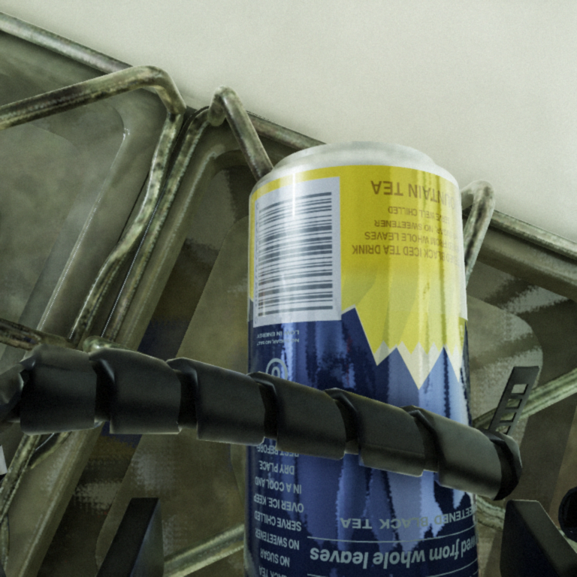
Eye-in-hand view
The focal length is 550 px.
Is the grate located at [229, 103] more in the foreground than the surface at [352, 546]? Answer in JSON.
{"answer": false}
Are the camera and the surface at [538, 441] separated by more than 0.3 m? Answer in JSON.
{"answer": false}
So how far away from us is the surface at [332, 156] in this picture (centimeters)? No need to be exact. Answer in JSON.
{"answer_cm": 13}
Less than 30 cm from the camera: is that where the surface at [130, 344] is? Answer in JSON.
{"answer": true}
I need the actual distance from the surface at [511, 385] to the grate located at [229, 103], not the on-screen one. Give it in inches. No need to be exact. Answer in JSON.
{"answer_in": 5}
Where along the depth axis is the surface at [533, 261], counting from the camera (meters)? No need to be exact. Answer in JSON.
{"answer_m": 0.23}
